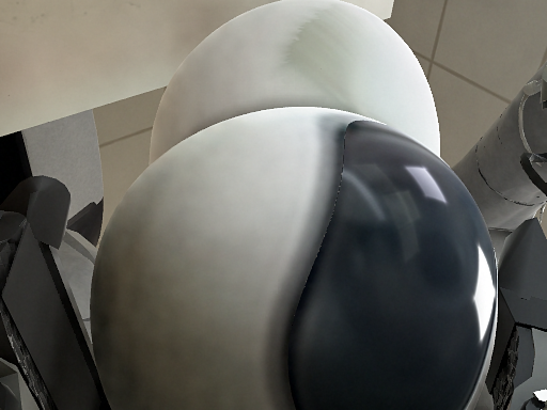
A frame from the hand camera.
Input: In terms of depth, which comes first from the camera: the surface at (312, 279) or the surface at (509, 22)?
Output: The surface at (312, 279).
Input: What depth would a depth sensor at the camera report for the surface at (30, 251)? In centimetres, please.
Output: Approximately 9.6 cm.
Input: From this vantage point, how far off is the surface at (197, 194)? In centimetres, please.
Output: Approximately 9.0 cm.
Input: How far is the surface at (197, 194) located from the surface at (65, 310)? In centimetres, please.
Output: Approximately 4.2 cm.
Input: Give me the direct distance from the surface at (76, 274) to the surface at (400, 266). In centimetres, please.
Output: Approximately 47.0 cm.
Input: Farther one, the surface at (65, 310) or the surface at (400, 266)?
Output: The surface at (65, 310).
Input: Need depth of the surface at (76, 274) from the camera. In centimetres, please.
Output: Approximately 51.0 cm.
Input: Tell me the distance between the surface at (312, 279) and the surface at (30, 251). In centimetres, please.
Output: Approximately 4.8 cm.
